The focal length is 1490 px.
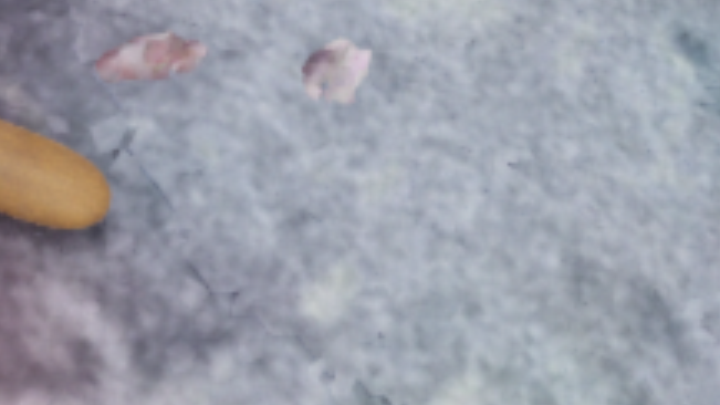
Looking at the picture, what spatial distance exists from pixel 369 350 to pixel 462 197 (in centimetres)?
7.1

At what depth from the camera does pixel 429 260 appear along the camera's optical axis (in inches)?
20.84

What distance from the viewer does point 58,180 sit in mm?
468

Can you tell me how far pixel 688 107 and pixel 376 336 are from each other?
177 millimetres

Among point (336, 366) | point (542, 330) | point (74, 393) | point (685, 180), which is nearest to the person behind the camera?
point (74, 393)

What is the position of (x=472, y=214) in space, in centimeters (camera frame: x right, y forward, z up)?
(4.0, 54.1, -0.4)

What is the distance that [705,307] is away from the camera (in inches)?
21.93

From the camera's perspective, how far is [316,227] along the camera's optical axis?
20.38 inches

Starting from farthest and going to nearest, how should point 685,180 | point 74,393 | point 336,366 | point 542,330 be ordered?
point 685,180 > point 542,330 > point 336,366 > point 74,393

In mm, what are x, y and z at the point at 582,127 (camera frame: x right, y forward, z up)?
(83, 575, 28)

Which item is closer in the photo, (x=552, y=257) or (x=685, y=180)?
(x=552, y=257)

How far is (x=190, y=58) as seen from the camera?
52.2 cm

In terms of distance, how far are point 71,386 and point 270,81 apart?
137mm

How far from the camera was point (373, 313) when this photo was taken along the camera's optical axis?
0.51 m

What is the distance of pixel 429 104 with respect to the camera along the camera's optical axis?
1.818ft

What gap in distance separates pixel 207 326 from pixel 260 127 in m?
0.08

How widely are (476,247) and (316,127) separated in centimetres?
7.1

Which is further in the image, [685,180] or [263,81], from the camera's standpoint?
[685,180]

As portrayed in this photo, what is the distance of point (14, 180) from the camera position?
1.523 ft

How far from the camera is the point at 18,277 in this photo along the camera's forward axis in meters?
0.47

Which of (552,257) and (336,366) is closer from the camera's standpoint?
(336,366)

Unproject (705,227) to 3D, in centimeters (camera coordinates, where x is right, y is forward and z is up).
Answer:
(12.9, 57.8, -1.0)

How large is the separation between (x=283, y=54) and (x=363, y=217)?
2.62 inches
